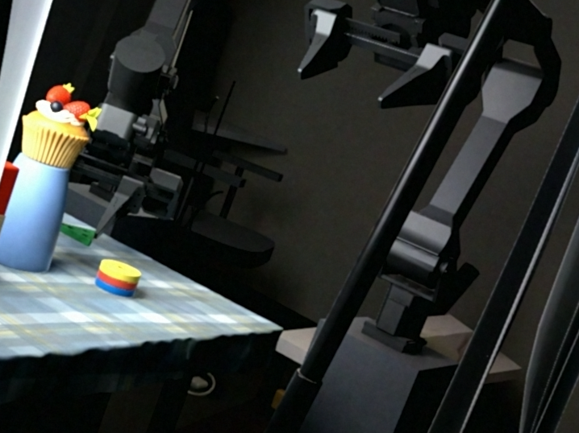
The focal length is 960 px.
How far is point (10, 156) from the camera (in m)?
1.99
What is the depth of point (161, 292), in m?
1.05
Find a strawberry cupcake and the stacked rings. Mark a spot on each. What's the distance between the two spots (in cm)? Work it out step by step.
Strawberry cupcake: pixel (47, 138), depth ~ 92.6 cm
Stacked rings: pixel (118, 269), depth ~ 98.3 cm
Difference in the image plane ~ 14.6 cm
Depth difference = 98.3 - 92.6 = 5.7 cm
Straight-line distance = sqrt(difference in the image plane**2 + depth difference**2) = sqrt(14.6**2 + 5.7**2) = 15.7 cm
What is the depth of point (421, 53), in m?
0.91
